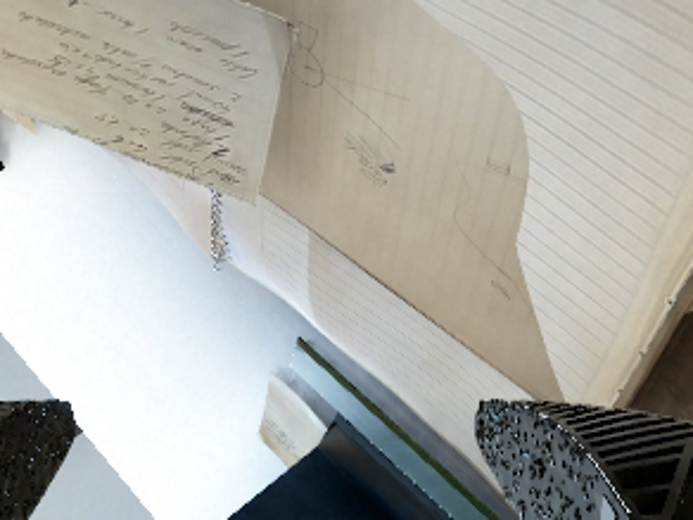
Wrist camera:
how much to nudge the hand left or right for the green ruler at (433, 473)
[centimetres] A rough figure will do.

Right: 8 cm.

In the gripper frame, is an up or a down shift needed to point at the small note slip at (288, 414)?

Down.

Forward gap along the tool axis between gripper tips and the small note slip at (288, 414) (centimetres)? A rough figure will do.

35 cm.

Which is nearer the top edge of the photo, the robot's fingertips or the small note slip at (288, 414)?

The robot's fingertips.

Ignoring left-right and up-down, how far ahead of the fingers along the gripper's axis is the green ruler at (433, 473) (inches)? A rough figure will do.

10 in.

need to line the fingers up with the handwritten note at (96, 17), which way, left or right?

Left.

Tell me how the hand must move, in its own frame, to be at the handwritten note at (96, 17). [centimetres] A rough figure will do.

Left: 7 cm, up: 7 cm, forward: 16 cm.

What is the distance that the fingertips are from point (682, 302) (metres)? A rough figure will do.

0.15 m.

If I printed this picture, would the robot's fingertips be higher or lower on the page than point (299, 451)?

Higher.

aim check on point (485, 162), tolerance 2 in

No.

